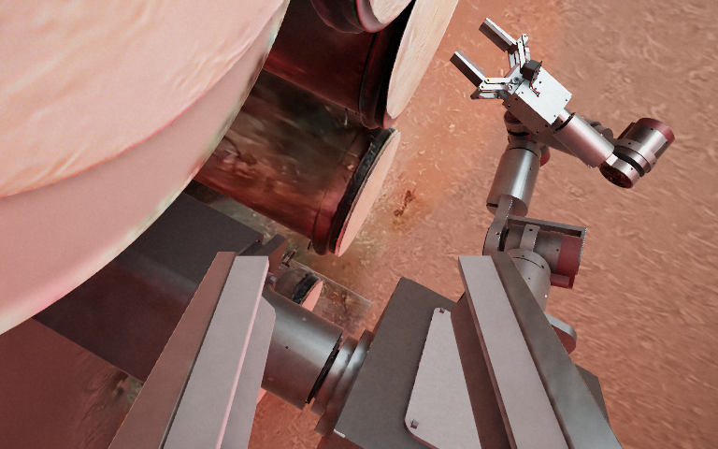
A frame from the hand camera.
**Can you tell if pixel (145,251) is closer to the camera than pixel (164,56)?**
no

**From the camera, how far is pixel (134,410) (centimetres)? Digits only.**
7.3

**Give me the depth of pixel (635,172). Give it in centimetres. Digits only.**
76.9

**hey which is further back, pixel (404,342) or pixel (376,44)**
pixel (376,44)

**What's the distance to pixel (166,260) from the camera position (centimetres)? Digits only.**
46.8

**How far is pixel (404,342) away from pixel (635,172) (centimetres)? Digits only.**
53.1

